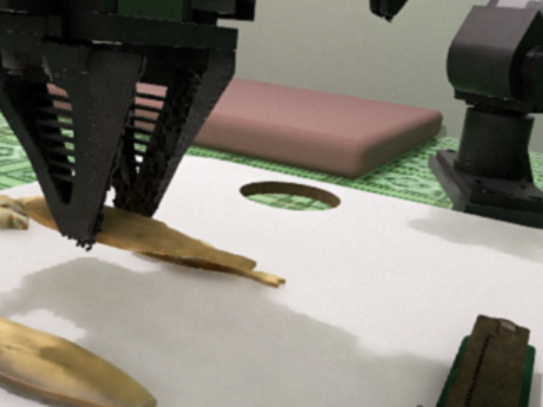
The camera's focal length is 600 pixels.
Query: Need the closer of the pale elongated curved chunk at x=10, y=219 and the flat brown wooden paddle at x=140, y=237 to the camera.
Result: The flat brown wooden paddle
Query: Taking depth into account, what's the distance between the spot at x=492, y=114 and the flat brown wooden paddle at x=140, y=237?
Result: 16.5 inches
Query: Which object lies further away from the lens, the spot at x=342, y=224 or the spot at x=137, y=371?
Result: The spot at x=342, y=224
Query: Camera-to-spot at x=492, y=114 range?
Result: 21.6 inches
